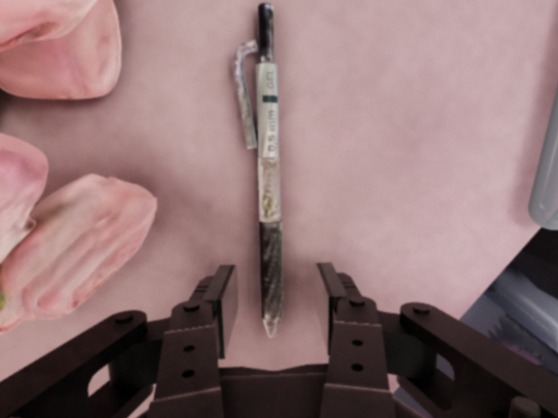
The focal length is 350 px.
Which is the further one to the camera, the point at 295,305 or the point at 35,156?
the point at 295,305

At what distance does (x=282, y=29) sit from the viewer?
0.474 feet

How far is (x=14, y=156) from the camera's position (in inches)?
3.36

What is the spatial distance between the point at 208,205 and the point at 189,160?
0.84 inches

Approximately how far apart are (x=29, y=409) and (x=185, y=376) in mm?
32

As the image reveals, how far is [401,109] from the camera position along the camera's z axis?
15.0 cm

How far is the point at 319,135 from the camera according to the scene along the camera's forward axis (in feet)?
0.500

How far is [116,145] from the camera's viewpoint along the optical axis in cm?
15.3

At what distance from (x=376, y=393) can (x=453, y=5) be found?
0.153 meters

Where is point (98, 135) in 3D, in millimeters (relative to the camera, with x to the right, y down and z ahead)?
(-77, -31, 152)

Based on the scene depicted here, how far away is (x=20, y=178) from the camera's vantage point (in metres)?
0.086

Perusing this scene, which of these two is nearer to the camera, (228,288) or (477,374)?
(477,374)

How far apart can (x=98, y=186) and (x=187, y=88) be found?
0.058 meters

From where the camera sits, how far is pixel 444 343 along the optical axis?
88 millimetres

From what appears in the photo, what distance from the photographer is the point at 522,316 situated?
54.5 cm

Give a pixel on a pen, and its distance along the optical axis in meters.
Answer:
(265,24), 0.137 meters

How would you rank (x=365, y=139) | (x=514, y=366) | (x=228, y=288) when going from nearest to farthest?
(x=514, y=366) → (x=228, y=288) → (x=365, y=139)

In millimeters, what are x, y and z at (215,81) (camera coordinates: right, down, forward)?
(-27, -53, 148)
